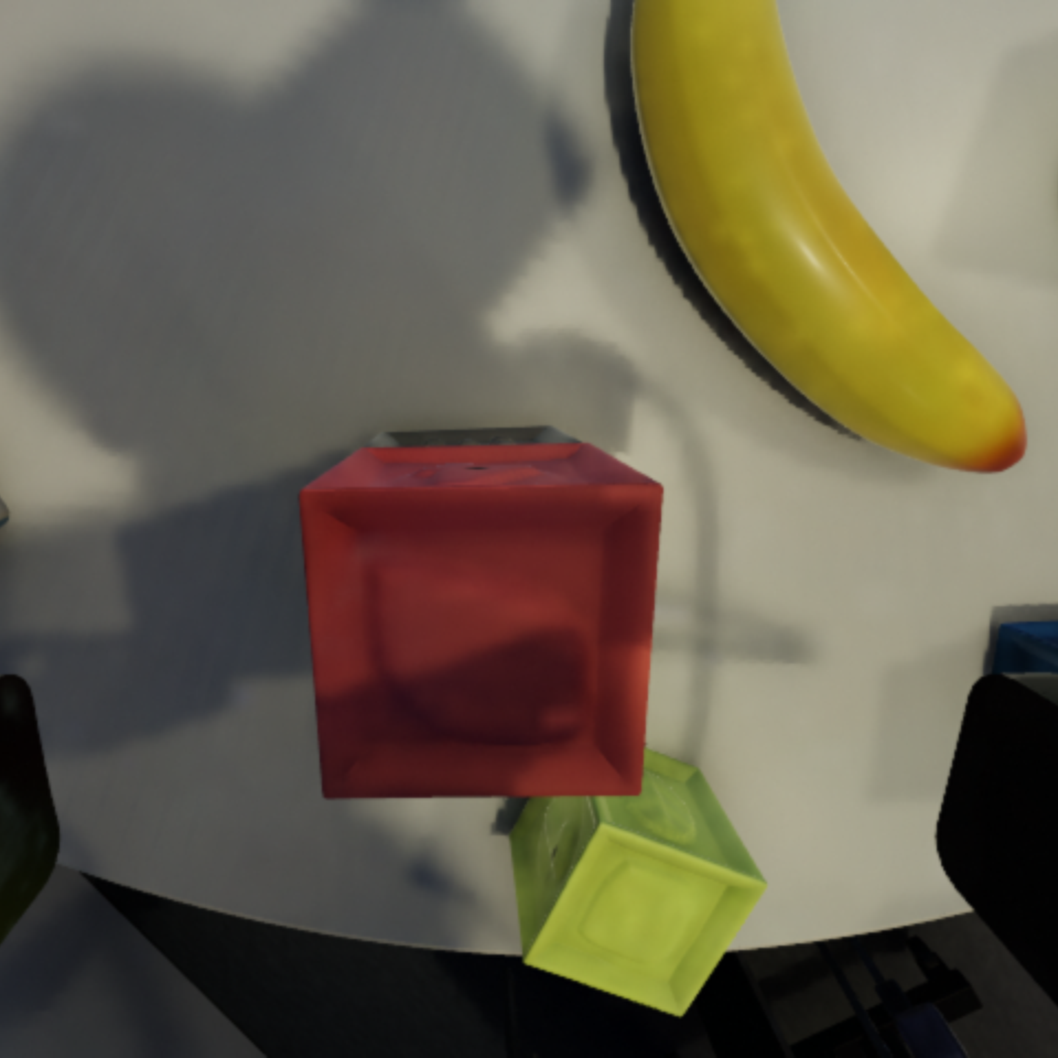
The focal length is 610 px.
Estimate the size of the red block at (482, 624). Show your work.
Actual size ≈ 7.3 cm
Endpoints: (479, 445), (486, 797)
Apparent size = √((486 − 479)² + (797 − 445)²) = 352 px
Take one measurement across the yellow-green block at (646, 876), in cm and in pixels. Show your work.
Actual size ≈ 8.2 cm
Endpoints: (511, 830), (750, 912)
Apparent size = √((750 − 511)² + (912 − 830)²) = 253 px
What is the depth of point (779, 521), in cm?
20.1
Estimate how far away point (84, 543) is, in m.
0.202
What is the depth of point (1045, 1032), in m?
1.236
